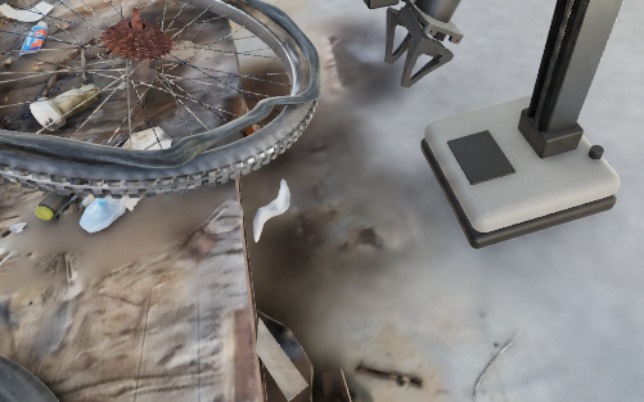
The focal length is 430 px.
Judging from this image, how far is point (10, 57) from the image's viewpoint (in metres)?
1.101

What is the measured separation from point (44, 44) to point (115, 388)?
0.933 meters

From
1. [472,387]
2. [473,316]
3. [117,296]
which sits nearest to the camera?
[117,296]

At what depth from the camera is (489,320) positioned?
1228 millimetres

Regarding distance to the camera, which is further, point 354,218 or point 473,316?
point 354,218

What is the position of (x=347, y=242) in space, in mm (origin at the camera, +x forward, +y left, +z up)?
(1487, -102, -143)

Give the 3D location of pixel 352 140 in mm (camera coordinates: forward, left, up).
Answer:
(1783, -143, 251)

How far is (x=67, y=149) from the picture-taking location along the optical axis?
0.595m

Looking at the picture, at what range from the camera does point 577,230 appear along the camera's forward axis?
134.4cm

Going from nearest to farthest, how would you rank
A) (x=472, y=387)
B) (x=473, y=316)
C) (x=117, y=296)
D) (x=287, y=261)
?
(x=117, y=296), (x=472, y=387), (x=473, y=316), (x=287, y=261)

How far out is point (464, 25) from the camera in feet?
7.041

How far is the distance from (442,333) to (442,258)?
0.250 m

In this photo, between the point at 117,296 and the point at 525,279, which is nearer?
the point at 117,296

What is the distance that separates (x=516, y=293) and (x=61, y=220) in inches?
45.97

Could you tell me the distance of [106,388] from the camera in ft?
1.729

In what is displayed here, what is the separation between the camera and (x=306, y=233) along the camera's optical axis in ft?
5.062

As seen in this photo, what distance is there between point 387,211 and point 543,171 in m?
0.532

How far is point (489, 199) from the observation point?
48.81 inches

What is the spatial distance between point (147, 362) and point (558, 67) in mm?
1132

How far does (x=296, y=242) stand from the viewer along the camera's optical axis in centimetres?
152.8

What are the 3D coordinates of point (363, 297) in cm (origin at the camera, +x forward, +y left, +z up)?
(135.1, -14.1, -30.5)

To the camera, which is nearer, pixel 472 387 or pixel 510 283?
pixel 472 387

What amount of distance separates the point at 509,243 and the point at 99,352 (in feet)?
3.959
